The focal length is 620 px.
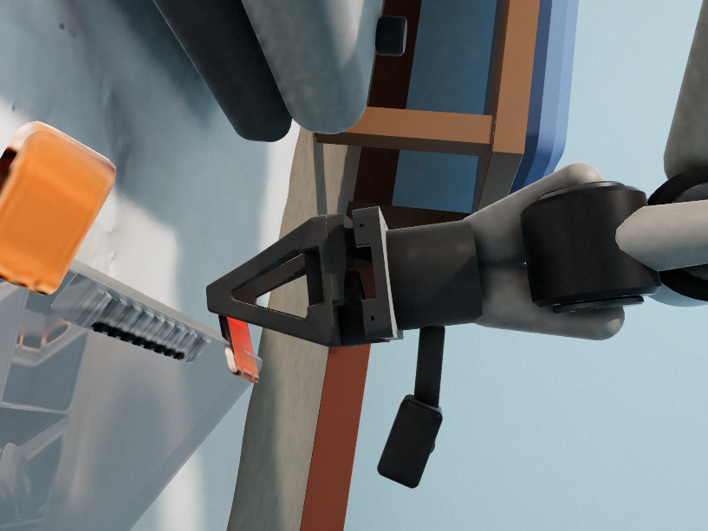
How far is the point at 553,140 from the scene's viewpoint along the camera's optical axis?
1210 millimetres

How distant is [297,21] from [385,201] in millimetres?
1422

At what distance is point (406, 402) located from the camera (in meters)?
0.318

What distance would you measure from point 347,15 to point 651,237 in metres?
0.336

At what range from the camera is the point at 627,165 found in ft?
6.104

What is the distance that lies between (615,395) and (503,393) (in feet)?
0.970

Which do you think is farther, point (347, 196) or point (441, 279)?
point (347, 196)

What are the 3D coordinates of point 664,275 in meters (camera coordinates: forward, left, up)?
(0.296, -0.145, -0.005)

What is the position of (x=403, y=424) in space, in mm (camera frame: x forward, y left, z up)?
(316, -25, -82)

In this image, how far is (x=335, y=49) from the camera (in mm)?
536

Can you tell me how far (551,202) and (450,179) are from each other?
1646 millimetres

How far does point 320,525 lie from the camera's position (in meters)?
1.679

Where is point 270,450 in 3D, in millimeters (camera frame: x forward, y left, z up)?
(1239, 170, -377)

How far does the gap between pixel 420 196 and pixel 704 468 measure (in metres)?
1.056

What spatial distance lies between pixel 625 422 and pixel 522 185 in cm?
76.2

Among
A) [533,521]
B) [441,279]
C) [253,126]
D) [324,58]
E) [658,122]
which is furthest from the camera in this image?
[658,122]

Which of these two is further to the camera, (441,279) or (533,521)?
(533,521)

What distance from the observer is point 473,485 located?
167.6cm

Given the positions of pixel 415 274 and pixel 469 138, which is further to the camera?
pixel 469 138

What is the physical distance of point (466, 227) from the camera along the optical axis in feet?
1.070

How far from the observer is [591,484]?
1647mm

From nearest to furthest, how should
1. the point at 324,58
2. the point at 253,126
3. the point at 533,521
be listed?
the point at 324,58
the point at 253,126
the point at 533,521

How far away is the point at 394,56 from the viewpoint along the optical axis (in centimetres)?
202.5
